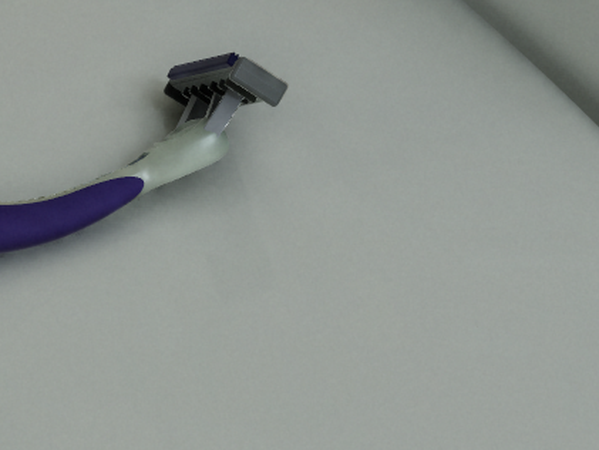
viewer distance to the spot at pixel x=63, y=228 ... 918 mm.
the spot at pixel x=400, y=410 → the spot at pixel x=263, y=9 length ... 123 mm.
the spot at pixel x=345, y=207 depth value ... 932 mm.
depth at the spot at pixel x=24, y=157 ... 941 mm.
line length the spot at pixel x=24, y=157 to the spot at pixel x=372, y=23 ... 82 mm.
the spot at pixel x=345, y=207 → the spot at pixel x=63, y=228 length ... 54 mm.
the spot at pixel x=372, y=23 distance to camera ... 981 mm.
